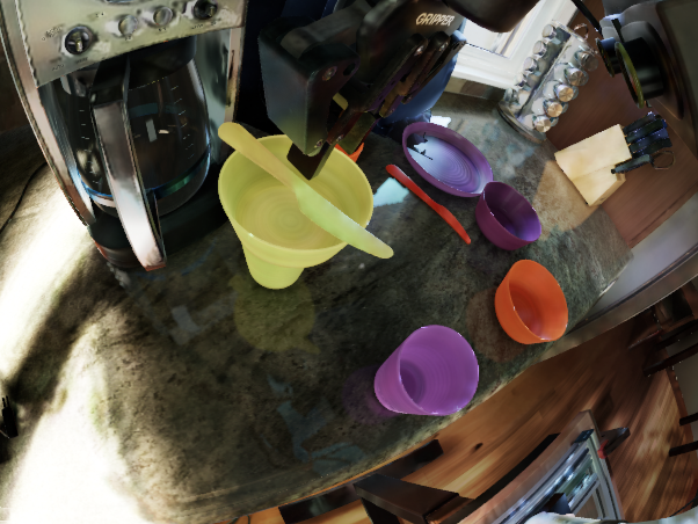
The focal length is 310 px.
What's the camera's distance to the point at (446, 179)? (Unit: centimetres)
Answer: 50.0
I want to know how far the glass coffee carafe @ (145, 121) is from the camera. (Unit: centimetres)
Answer: 19.4
Compute the depth of the purple bowl @ (497, 213) in camera coordinates. (Unit: centimetres)
Answer: 49.5
Give me the range from the camera to the purple cup @ (411, 385). (Unit: centimetres)
Answer: 30.6
Estimate the distance from the camera to the purple plate @ (464, 169). (Unit: centimetres)
Answer: 53.3
For the orange bowl @ (532, 307) and the point at (453, 29), how much farther from the camera is the first? (Unit: centimetres)
Answer: 28.7
How big is the depth gap between the wooden knife block @ (593, 166) and the yellow utensil @ (242, 144)? (Unit: centimetres)
Answer: 39.0
